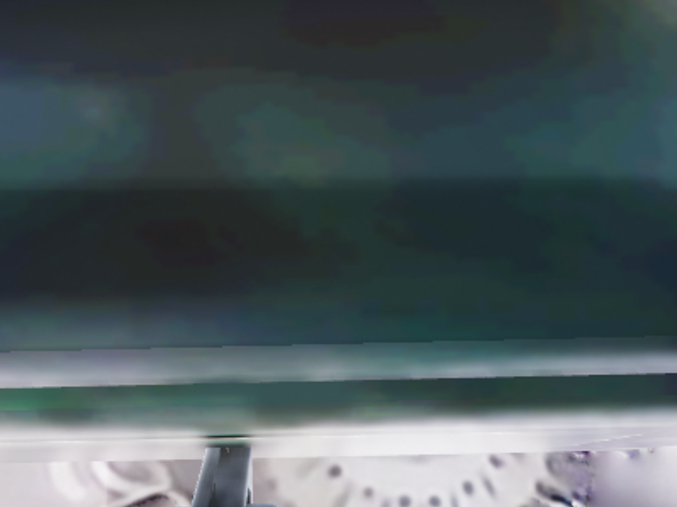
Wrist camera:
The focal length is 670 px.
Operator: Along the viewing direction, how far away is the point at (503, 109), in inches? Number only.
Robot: 3.7
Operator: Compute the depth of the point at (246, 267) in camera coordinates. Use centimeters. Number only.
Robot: 8.6
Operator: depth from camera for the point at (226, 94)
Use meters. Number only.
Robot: 0.094
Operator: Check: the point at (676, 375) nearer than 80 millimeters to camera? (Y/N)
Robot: N
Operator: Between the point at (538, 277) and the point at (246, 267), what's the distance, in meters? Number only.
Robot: 0.037
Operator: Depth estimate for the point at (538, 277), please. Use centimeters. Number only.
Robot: 8.7
